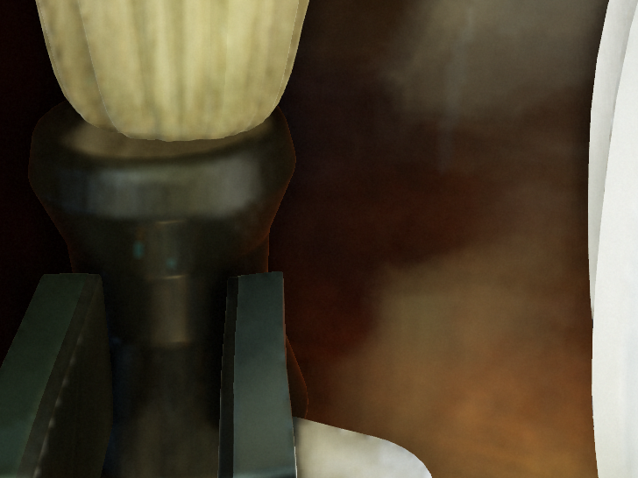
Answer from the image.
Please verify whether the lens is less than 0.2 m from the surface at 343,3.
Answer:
yes
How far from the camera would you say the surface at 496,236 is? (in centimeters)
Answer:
That's 12.6 cm.
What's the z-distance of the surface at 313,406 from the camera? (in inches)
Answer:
Estimated at 5.8 in.
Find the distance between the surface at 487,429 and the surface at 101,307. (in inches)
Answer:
2.4 in or so.
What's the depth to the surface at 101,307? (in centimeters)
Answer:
Estimated at 10.8 cm.
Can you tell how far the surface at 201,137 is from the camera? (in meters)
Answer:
Maybe 0.102 m.
